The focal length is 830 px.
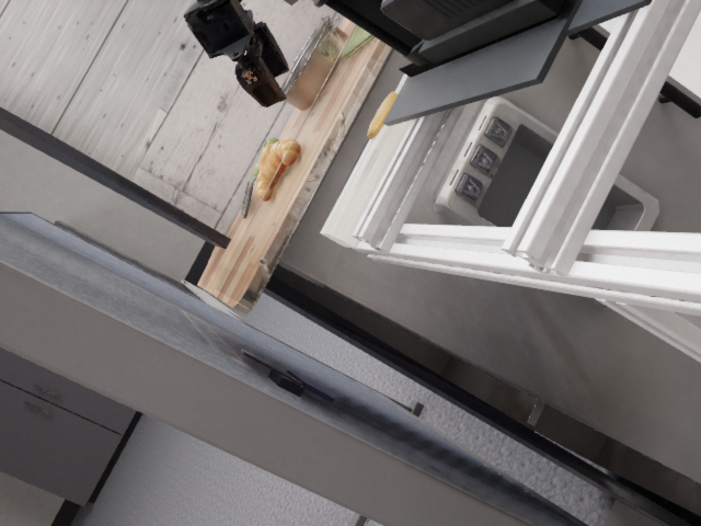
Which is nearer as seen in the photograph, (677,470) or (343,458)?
(343,458)

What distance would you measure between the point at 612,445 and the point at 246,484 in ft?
4.960

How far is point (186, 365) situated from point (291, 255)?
20.4 cm

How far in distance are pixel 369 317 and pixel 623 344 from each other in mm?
310

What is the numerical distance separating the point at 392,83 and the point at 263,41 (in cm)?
16.4

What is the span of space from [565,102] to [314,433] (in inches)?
15.74

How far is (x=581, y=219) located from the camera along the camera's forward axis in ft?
1.002

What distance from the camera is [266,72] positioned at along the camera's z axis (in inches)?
29.55

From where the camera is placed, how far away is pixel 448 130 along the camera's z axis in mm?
497

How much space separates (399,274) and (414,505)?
0.224 m

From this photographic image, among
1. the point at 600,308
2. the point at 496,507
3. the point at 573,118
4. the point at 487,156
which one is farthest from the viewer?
the point at 600,308

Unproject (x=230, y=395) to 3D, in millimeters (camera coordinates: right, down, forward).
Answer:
(-75, 83, 520)

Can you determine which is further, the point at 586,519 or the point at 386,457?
the point at 586,519

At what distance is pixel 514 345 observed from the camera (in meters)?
0.761

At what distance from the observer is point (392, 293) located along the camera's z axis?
724 mm

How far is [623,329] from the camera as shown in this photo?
0.792 metres

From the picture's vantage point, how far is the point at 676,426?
81.7 cm

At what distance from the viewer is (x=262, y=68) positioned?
2.444 feet

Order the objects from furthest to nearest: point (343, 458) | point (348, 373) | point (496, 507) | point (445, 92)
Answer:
point (348, 373)
point (496, 507)
point (343, 458)
point (445, 92)

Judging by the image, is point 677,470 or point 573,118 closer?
point 573,118

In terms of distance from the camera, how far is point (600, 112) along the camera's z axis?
12.02 inches

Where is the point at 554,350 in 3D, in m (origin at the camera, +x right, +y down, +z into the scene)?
(0.189, 0.081, 0.773)

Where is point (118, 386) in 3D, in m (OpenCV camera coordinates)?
(-0.140, 0.075, 0.500)
